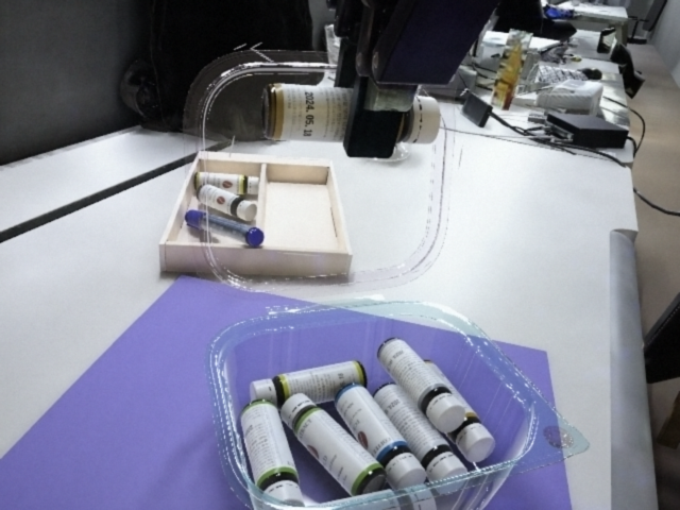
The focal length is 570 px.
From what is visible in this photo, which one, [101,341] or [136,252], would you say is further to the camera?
[136,252]

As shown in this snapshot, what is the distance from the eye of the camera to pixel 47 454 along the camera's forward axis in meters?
0.336

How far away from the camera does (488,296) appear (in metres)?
0.552

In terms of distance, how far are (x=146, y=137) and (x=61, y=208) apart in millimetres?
280

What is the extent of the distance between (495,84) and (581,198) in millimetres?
581

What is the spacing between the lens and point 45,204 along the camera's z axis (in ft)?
2.107

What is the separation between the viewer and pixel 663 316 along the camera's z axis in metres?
0.521

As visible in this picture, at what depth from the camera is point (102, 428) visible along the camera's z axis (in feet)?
1.171

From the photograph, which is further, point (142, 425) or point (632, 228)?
point (632, 228)

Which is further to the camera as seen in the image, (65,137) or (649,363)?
(65,137)

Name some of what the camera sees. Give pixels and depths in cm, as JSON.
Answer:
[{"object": "blue banded bottle", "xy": [381, 429], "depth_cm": 34.2}, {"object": "green banded bottle", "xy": [309, 431], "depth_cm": 34.0}, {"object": "white bottle", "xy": [294, 106], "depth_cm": 23.6}]

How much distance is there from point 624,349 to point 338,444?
308mm

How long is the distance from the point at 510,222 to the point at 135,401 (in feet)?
1.676

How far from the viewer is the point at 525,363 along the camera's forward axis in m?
0.458

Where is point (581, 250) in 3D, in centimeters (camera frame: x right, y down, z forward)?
(28.4, -0.6, 66.8)

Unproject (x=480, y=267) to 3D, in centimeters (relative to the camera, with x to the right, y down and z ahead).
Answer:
(15.0, 1.3, 60.6)

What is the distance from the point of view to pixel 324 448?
330 millimetres

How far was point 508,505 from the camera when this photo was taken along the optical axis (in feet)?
1.098
